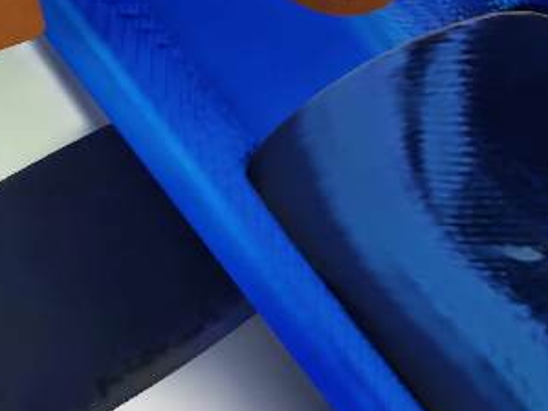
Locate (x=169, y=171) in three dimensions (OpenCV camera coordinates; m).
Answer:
(-0.046, -0.015, 0.610)

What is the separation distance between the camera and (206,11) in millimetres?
813

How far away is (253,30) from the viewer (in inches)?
31.70

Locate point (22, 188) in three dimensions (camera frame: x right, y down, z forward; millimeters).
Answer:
(-124, -9, 675)

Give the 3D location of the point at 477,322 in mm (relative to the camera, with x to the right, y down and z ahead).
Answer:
(97, 55, 650)

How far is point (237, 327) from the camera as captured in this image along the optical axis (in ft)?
2.15

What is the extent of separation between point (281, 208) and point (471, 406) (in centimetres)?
13.4

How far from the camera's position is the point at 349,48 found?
79.2cm

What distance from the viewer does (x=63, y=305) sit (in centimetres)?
65.0

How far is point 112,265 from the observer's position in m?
0.66

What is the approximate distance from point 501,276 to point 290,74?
0.21 m

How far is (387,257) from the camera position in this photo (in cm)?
65.8

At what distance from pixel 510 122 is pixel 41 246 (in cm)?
24.2

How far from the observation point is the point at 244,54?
805 mm

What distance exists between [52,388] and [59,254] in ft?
0.22

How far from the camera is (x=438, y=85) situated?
0.71 meters

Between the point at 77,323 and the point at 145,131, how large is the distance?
0.10 metres
